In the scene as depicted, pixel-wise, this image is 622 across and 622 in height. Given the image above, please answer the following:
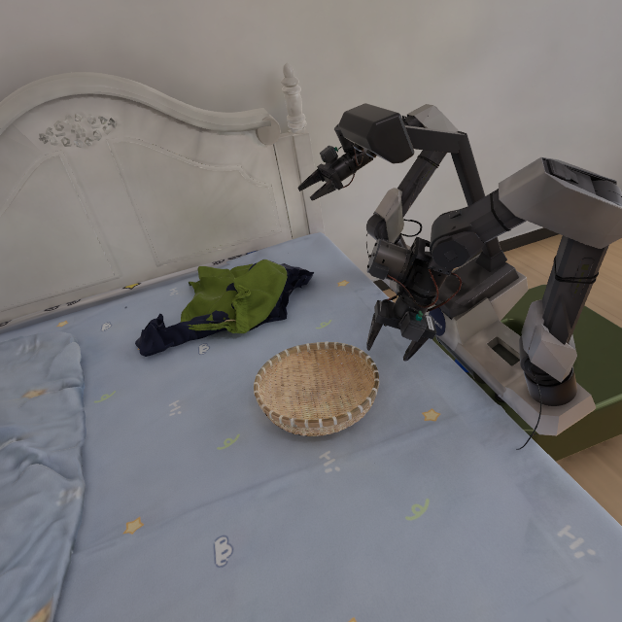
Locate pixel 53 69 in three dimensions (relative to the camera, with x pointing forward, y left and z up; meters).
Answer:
(1.382, 0.790, 0.742)

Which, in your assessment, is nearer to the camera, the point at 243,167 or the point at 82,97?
the point at 82,97

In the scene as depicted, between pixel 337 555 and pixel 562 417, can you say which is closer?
pixel 337 555

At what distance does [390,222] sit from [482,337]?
0.439 m

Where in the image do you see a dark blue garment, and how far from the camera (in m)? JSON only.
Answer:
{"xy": [163, 340], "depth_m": 1.306}

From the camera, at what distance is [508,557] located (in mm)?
704

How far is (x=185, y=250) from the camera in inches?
67.13

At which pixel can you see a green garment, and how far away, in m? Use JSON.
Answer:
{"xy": [254, 284], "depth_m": 1.360}

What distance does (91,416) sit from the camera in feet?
3.694

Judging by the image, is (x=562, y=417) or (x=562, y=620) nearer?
(x=562, y=620)

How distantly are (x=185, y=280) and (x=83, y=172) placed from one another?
18.89 inches

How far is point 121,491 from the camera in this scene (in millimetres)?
923

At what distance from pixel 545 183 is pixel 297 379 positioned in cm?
70.4

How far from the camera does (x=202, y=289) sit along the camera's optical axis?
4.991 feet

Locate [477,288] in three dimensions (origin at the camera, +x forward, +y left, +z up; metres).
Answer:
(1.078, -0.399, 0.055)

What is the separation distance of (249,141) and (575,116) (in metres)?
1.544

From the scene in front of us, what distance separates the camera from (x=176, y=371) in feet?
4.008

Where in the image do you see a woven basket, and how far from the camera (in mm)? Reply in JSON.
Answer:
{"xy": [289, 420], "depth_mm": 897}

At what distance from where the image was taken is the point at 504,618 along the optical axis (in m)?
0.638

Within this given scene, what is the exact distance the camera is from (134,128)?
1.457m
